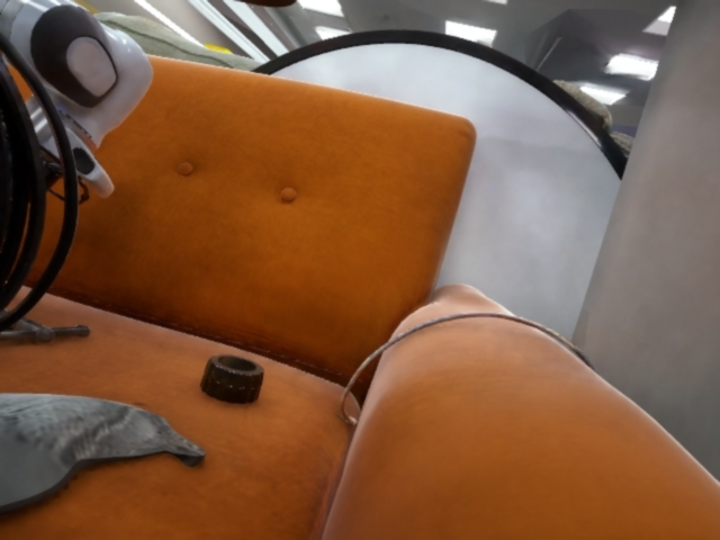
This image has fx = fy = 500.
the thin cable @ column 376, row 353 to the dark scalloped ring @ column 228, row 372 straight line ... 15.2 centimetres.
the black coiled cable @ column 8, row 257 to the surface at column 298, row 431 straight line ... 33.1 centimetres.
the surface at column 84, row 455 to the surface at column 447, row 36 straight line ... 91.2 centimetres.
the surface at column 656, row 415 to the surface at column 593, row 528 straight line ... 31.0 centimetres.
the surface at column 546, row 268 to the surface at column 35, row 294 straight line ... 84.7 centimetres.
estimated depth of the thin cable @ column 376, row 353 ... 52.6 centimetres.
depth reading for the dark scalloped ring @ column 228, row 372 ... 49.2 centimetres.
